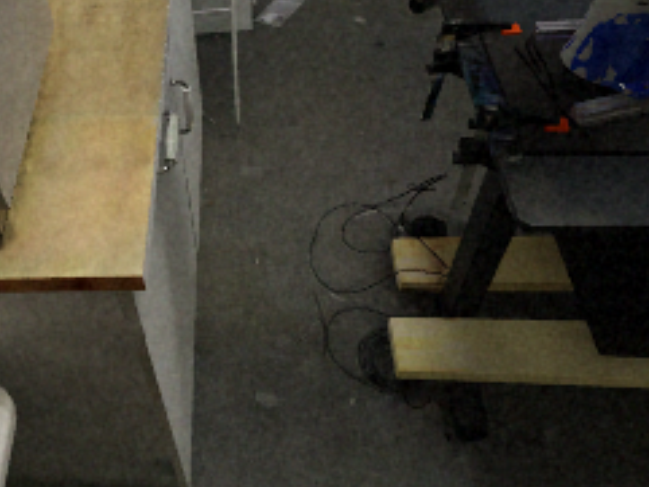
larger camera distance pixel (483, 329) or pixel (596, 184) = pixel (483, 329)
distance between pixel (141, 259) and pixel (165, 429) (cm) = 45.6
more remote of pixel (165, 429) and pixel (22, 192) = pixel (165, 429)
